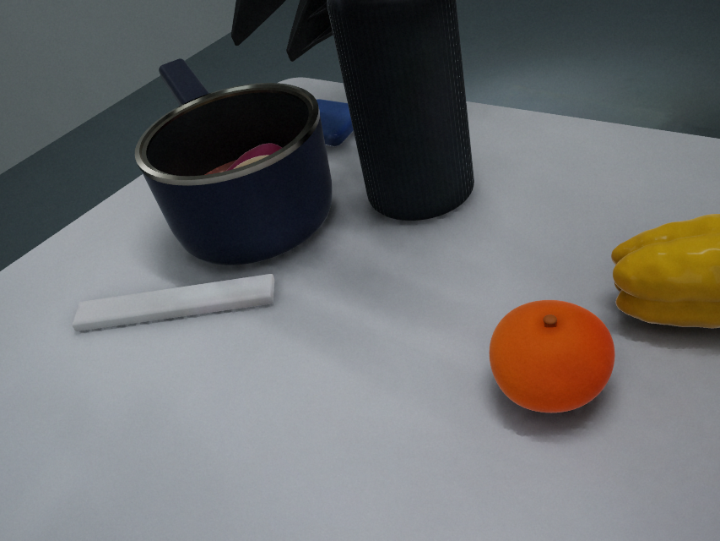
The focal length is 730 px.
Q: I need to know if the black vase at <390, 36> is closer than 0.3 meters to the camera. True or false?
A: false
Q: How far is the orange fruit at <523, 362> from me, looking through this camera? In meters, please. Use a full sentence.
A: The depth of the orange fruit at <523, 362> is 0.429 meters.
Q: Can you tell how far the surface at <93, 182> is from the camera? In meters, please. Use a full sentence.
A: The depth of the surface at <93, 182> is 2.417 meters.
